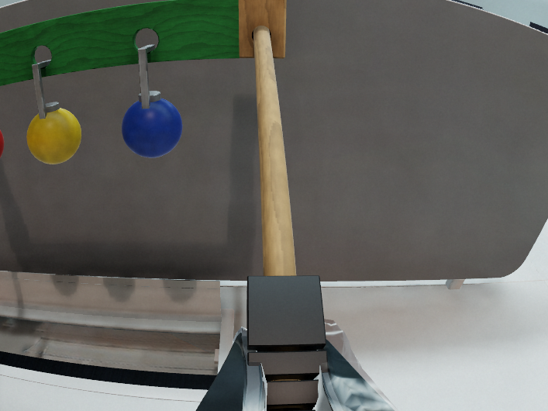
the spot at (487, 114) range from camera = 31.0 cm.
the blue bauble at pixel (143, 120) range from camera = 17.2 cm.
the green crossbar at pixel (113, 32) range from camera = 16.0 cm.
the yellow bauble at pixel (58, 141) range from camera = 17.3 cm.
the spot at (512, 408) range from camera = 29.9 cm.
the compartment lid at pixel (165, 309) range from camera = 38.3 cm.
